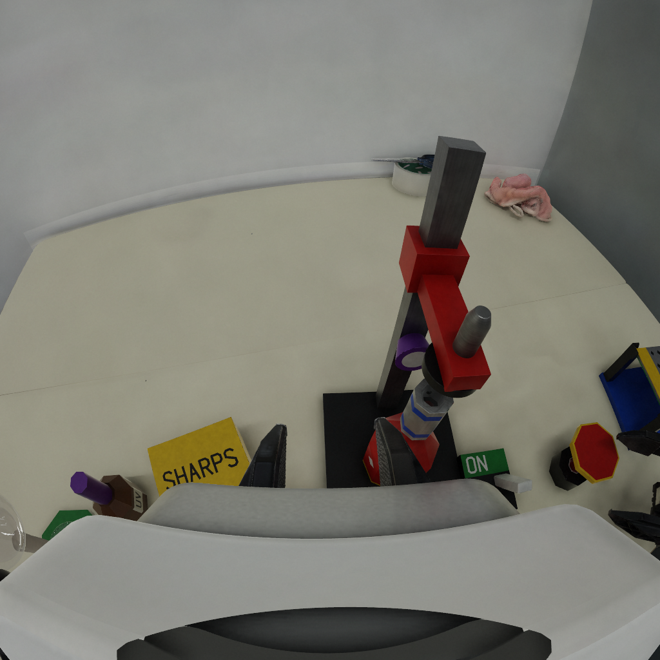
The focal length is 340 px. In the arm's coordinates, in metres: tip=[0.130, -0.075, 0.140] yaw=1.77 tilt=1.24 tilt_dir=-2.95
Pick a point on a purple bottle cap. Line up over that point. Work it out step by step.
Purple bottle cap: at (85, 484)
Spot straight below the gripper: (328, 502)
Error right in the picture ≈ -0.189 m
Error up in the picture ≈ -0.023 m (measured parallel to the ground, though from here the point appears above the landing spot)
Picture right, in the arm's axes = (cos(yaw), sin(yaw)) = (cos(1.77), sin(1.77)) = (-0.198, 0.980)
Picture up, in the arm's axes = (-sin(yaw), cos(yaw)) = (-0.980, -0.198)
Move = error right × picture right + error up × picture up = -0.189 × (-0.198, 0.980) + (-0.023) × (-0.980, -0.198) = (0.060, -0.181) m
Target = tip + move = (0.130, -0.075) + (0.060, -0.181) = (0.190, -0.256) m
Distance to move = √(0.060² + (-0.181)²) = 0.191 m
Lined up before moving (within 0.02 m)? 0.191 ≥ 0.02, so no
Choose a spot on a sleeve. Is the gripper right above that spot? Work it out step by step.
Sleeve: at (414, 414)
Spot straight below the gripper: (328, 502)
Error right in the picture ≈ 0.050 m
Error up in the picture ≈ 0.032 m
Picture right, in the arm's axes = (cos(yaw), sin(yaw)) = (cos(1.77), sin(1.77)) = (-0.198, 0.980)
Picture up, in the arm's axes = (-sin(yaw), cos(yaw)) = (-0.980, -0.198)
Move = error right × picture right + error up × picture up = 0.050 × (-0.198, 0.980) + 0.032 × (-0.980, -0.198) = (-0.041, 0.043) m
Target = tip + move = (0.130, -0.075) + (-0.041, 0.043) = (0.089, -0.032) m
Distance to move = √((-0.041)² + 0.043²) = 0.059 m
Lined up (within 0.02 m)? 0.059 ≥ 0.02, so no
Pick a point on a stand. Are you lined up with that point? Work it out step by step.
Stand: at (437, 276)
Spot straight below the gripper: (328, 502)
Error right in the picture ≈ 0.058 m
Error up in the picture ≈ 0.088 m
Picture right, in the arm's axes = (cos(yaw), sin(yaw)) = (cos(1.77), sin(1.77)) = (-0.198, 0.980)
Picture up, in the arm's axes = (-sin(yaw), cos(yaw)) = (-0.980, -0.198)
Move = error right × picture right + error up × picture up = 0.058 × (-0.198, 0.980) + 0.088 × (-0.980, -0.198) = (-0.098, 0.039) m
Target = tip + move = (0.130, -0.075) + (-0.098, 0.039) = (0.032, -0.036) m
Distance to move = √((-0.098)² + 0.039²) = 0.105 m
Lined up (within 0.02 m)? 0.105 ≥ 0.02, so no
